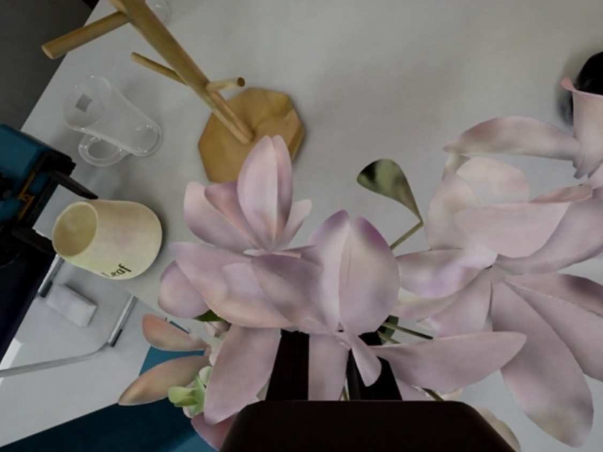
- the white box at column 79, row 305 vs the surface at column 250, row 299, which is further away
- the white box at column 79, row 305
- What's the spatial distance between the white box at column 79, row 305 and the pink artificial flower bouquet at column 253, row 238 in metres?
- 1.621 m
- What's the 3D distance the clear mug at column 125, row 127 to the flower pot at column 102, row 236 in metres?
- 0.162 m
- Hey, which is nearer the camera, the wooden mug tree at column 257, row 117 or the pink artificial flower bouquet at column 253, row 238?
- the pink artificial flower bouquet
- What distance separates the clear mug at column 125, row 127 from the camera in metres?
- 0.438 m
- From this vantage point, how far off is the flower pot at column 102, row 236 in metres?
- 0.377 m
